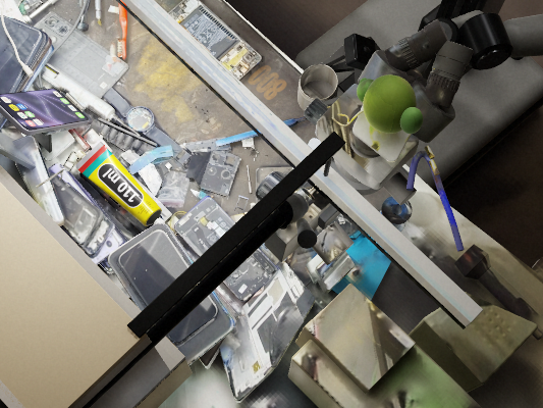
How long would a straight line from the point at (534, 136) to the purple smartphone at (42, 110) be? Answer: roughly 151 centimetres
How long would a straight line from the smartwatch at (140, 114) to the point at (219, 215) be? Answer: roughly 20 centimetres
How long would a straight line from the point at (87, 160) to the point at (520, 39) be? Answer: roughly 65 centimetres
How long would a straight line from the point at (183, 179) to the point at (245, 267) be? Answer: roughly 17 centimetres
Distance of the smartwatch at (140, 114) from the lens? Answer: 141 centimetres from the camera.
